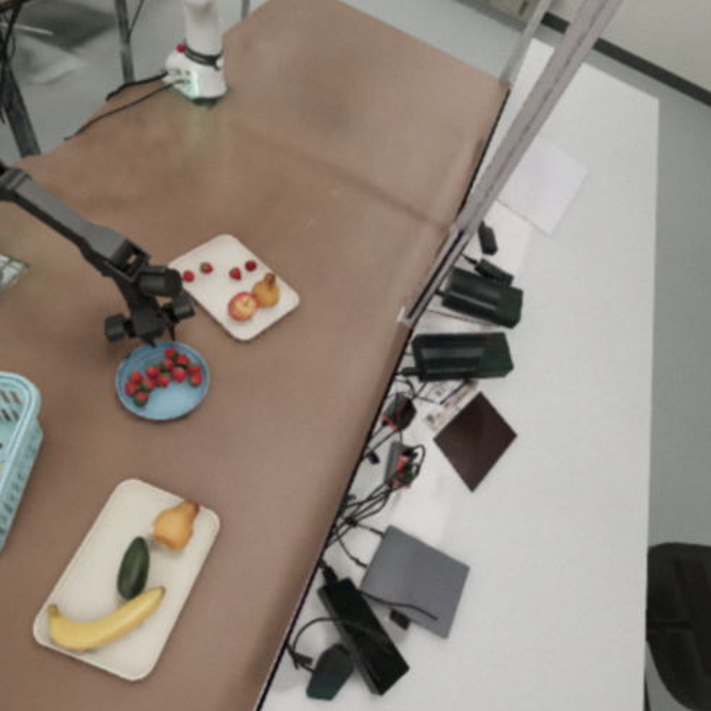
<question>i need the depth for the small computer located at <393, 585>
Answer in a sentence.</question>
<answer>The distance between the lens and the small computer located at <393, 585> is 0.993m.</answer>
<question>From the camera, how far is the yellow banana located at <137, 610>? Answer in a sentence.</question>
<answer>The yellow banana located at <137, 610> has a depth from the camera of 0.827m.</answer>
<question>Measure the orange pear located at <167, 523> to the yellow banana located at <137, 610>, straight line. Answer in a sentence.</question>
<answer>The orange pear located at <167, 523> and the yellow banana located at <137, 610> are 0.149m apart.</answer>
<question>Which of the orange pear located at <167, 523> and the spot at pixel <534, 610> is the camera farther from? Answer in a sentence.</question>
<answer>Depth comparison of the orange pear located at <167, 523> and the spot at pixel <534, 610>: the farther is the spot at pixel <534, 610>.</answer>
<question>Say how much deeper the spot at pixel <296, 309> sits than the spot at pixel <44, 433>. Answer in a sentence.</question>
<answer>Measured from the camera, the spot at pixel <296, 309> sits behind the spot at pixel <44, 433> by 0.333m.</answer>
